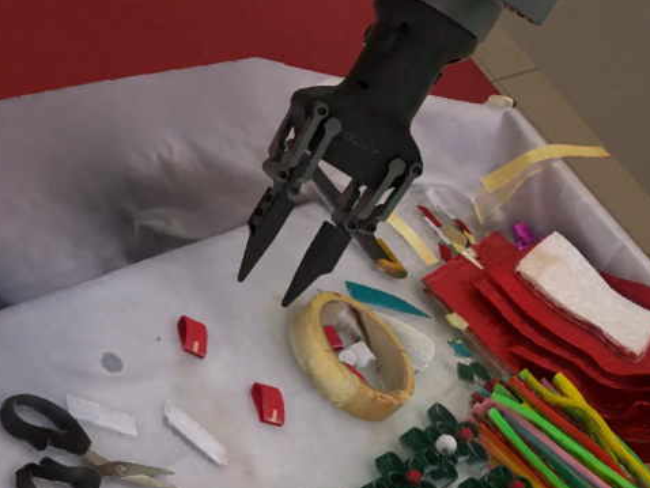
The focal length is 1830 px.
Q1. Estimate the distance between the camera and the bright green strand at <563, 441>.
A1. 1.26 metres.

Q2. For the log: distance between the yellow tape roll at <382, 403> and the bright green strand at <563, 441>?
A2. 0.16 metres.

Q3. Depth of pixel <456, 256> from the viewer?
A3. 1.43 metres.

